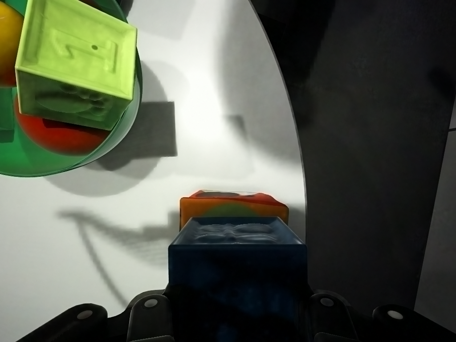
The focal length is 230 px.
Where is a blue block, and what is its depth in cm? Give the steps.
Location: (230, 275)
Edges: (168, 279), (307, 279)
Size in the image = 307 − 168 = 139 px
True size ≈ 5.4 cm
Depth = focal length × true size ÷ size in the image = 230 × 5.4 ÷ 139 = 8.9 cm
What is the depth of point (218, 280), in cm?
9.2
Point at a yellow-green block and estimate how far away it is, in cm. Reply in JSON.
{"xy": [72, 52], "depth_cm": 12.5}
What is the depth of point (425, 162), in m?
1.001
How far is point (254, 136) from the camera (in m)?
0.245
